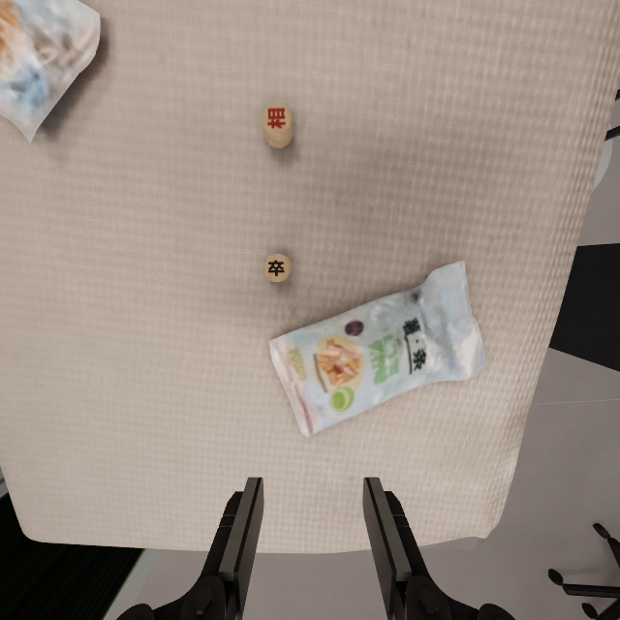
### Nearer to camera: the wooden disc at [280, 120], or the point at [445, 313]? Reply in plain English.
Between the wooden disc at [280, 120] and the point at [445, 313], the lens is nearest to the wooden disc at [280, 120].

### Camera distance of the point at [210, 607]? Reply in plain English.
The point at [210, 607] has a depth from the camera of 6.6 centimeters.

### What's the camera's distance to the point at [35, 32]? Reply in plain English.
The estimated depth of the point at [35, 32] from the camera is 16.2 centimeters.

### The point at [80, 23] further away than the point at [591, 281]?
nope

